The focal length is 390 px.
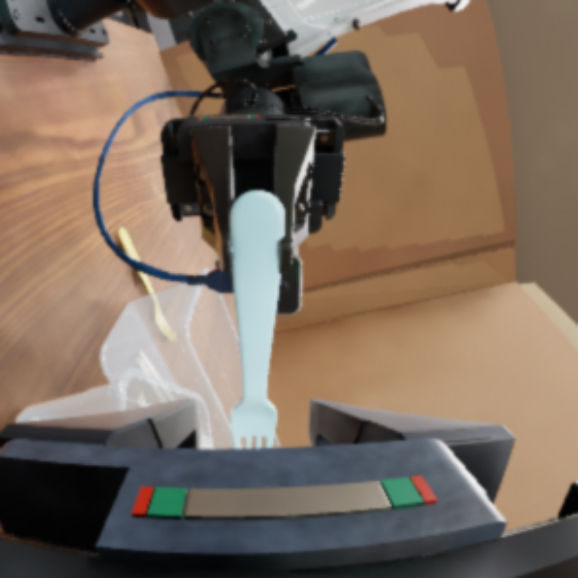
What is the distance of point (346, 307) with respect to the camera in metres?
1.066

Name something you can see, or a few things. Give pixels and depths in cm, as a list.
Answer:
- pale blue fork (262, 231): 15.1 cm

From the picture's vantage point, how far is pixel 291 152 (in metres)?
0.179

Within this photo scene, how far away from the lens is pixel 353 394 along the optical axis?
0.819 m

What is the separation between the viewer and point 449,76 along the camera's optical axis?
787 millimetres

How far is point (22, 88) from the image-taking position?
0.276 meters

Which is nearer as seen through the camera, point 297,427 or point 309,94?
point 309,94

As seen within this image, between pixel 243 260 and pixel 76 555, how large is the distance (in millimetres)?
132

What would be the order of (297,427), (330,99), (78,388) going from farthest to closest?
(297,427) → (78,388) → (330,99)

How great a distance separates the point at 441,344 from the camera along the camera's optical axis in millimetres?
888

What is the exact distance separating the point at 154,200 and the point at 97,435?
55.4cm

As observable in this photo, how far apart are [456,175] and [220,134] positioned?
0.872 meters

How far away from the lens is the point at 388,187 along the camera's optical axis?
0.914m

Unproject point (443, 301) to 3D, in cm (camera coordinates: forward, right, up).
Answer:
(103.4, 42.6, -2.6)

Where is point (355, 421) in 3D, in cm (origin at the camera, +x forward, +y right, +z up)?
(7.5, 1.4, -2.6)

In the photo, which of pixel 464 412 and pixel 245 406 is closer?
pixel 245 406

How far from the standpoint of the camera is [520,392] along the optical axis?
2.275ft

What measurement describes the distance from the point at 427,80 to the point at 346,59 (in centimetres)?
67.3
